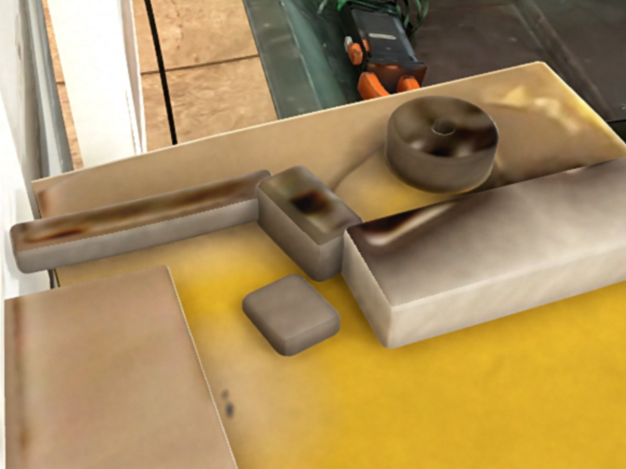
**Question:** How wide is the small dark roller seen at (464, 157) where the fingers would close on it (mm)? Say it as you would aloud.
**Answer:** thirty-eight millimetres

